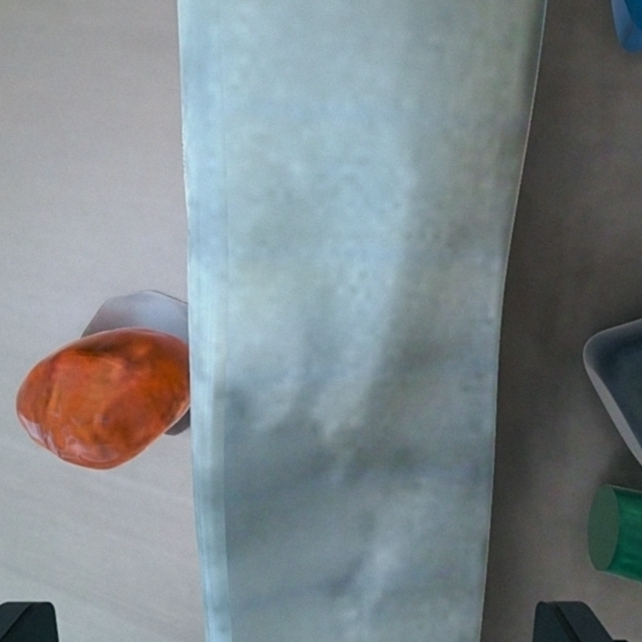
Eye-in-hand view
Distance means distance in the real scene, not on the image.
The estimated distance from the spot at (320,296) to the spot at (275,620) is 0.081 m.
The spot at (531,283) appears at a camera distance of 0.183 m.
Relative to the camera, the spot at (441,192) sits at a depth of 0.096 m.
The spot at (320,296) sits 0.097 m from the camera.
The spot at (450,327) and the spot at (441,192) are 0.032 m apart.
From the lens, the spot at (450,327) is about 0.106 m away.
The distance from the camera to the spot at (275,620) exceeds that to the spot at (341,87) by 0.021 m.
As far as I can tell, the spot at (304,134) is 0.088 m from the camera.
